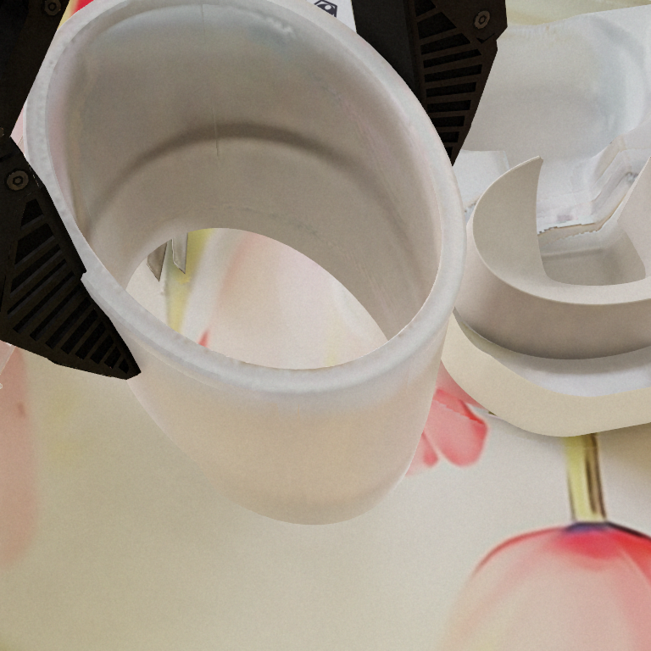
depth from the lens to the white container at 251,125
Approximately 0.321 m.
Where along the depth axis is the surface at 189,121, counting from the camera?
Approximately 0.322 m.
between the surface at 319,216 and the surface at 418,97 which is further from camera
The surface at 319,216.
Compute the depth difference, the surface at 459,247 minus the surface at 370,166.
Approximately -0.057 m.
